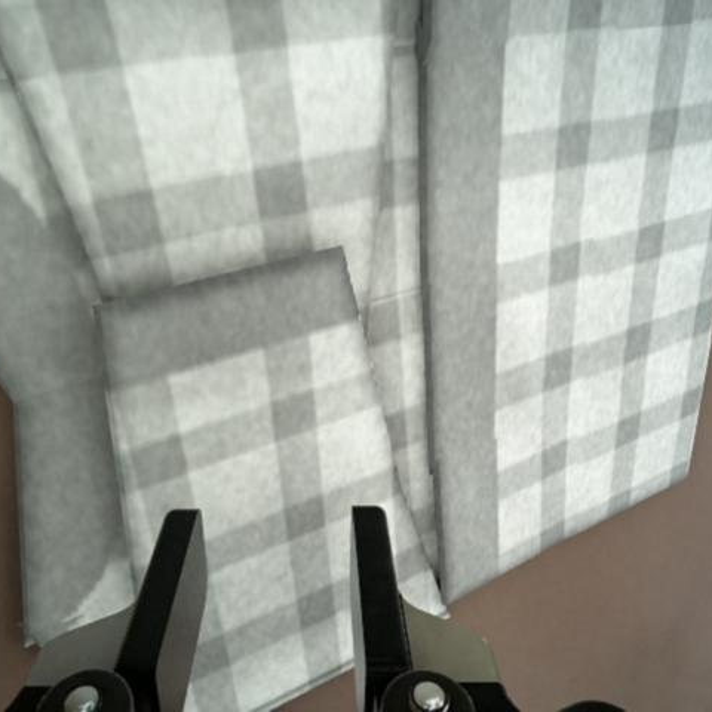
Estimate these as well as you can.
**Question:** In the gripper's own coordinates, how far up or down is the surface at x=12, y=31 from its approach axis? I need it in centimeters. Return JSON. Positive means up.
**Answer:** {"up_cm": 9.3}

**Question:** right shift needed to reach the surface at x=12, y=31? Return JSON.
**Answer:** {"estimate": false}

**Question:** The surface at x=198, y=294: still ahead of the fingertips after they advance 2 centimetres in the direction they face? Return JSON.
**Answer:** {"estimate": true}

